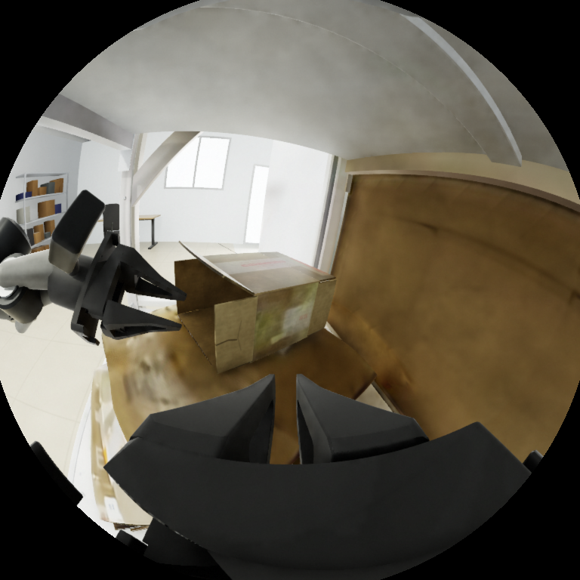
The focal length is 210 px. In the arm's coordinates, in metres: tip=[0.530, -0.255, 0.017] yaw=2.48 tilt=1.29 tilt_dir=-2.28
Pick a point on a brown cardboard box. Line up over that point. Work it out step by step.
Brown cardboard box: pixel (276, 297)
Going straight down, the gripper lands at: (269, 451)
Offset right in the picture ~ -0.010 m, ignoring height (the point only appears right of the landing spot because of the viewpoint)
Offset up in the picture ~ 0.129 m
Picture right, in the arm's axes = (cos(yaw), sin(yaw)) = (cos(2.48), sin(2.48)) = (-0.789, 0.614)
Picture up, in the arm's axes = (-sin(yaw), cos(yaw)) = (-0.614, -0.789)
Move = offset right * picture right + offset up * picture up = -0.010 * (-0.789, 0.614) + 0.129 * (-0.614, -0.789) = (-0.071, -0.108) m
Goal = tip + move = (0.530, -0.255) + (-0.071, -0.108) = (0.459, -0.363) m
Distance to move = sqrt((-0.071)**2 + (-0.108)**2) = 0.129 m
Already lined up (within 0.02 m)? 0.129 >= 0.02, so no
